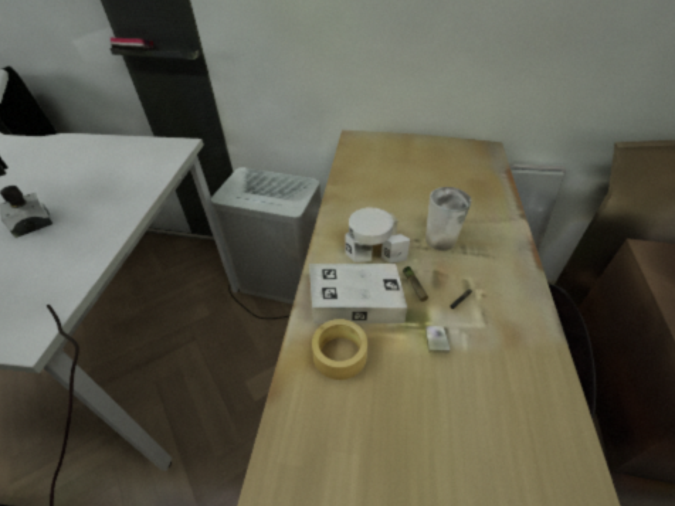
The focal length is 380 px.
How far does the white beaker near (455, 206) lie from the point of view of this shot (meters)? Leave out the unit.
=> 0.898
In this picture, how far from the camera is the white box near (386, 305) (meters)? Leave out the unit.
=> 0.736
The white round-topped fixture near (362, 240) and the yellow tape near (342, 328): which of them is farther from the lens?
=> white round-topped fixture
